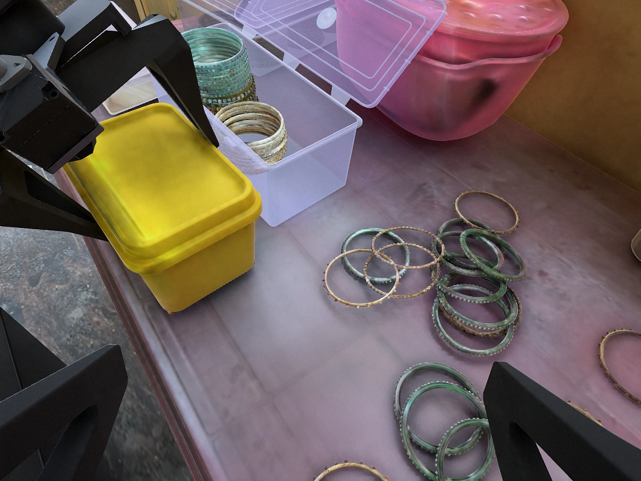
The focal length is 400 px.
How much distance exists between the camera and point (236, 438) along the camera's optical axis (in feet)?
0.764

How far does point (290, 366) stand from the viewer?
0.262m

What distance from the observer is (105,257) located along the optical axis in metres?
0.314

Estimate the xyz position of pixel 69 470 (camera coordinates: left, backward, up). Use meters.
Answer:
(0.055, -0.088, -0.051)

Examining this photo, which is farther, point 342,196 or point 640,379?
point 342,196

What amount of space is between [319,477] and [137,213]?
179 millimetres

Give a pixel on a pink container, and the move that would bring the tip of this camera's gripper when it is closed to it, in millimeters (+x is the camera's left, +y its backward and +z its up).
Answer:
(457, 104), offset (-125, -245, 156)

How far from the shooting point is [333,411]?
24.4 centimetres

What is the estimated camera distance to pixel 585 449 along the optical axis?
0.235ft

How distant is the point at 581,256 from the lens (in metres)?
0.328

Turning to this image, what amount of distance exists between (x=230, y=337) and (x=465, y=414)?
0.158 metres

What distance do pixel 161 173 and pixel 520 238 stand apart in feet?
0.941

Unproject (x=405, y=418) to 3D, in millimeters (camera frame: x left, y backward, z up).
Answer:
(-49, -232, -103)

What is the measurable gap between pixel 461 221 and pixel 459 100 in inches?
4.20

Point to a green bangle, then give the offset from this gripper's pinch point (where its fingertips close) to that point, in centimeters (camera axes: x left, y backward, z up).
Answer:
(482,240), offset (-13.5, -21.5, 3.6)

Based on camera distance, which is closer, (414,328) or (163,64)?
(163,64)

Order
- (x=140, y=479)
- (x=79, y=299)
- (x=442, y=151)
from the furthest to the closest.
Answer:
(x=79, y=299)
(x=140, y=479)
(x=442, y=151)

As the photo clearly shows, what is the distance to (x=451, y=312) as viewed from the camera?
271mm

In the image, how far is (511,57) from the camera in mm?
325
